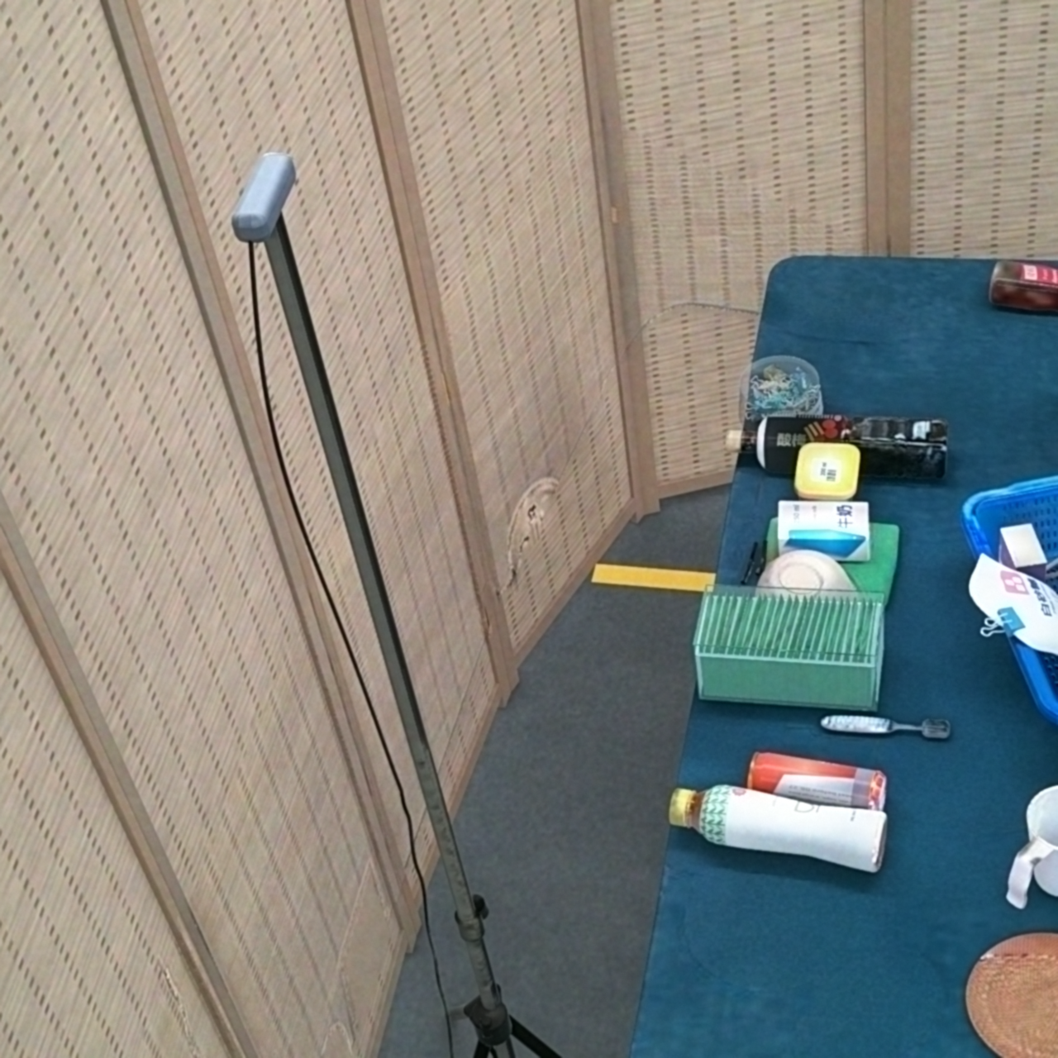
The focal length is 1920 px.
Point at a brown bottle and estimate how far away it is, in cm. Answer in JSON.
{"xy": [1007, 278], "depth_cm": 259.2}
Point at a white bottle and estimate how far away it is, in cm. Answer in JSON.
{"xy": [716, 818], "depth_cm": 202.8}
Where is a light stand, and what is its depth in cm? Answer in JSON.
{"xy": [488, 1021], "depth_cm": 226.2}
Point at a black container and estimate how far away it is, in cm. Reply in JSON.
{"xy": [781, 445], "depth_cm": 241.8}
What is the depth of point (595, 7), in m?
2.762
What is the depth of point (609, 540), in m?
3.382
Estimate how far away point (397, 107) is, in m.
2.437
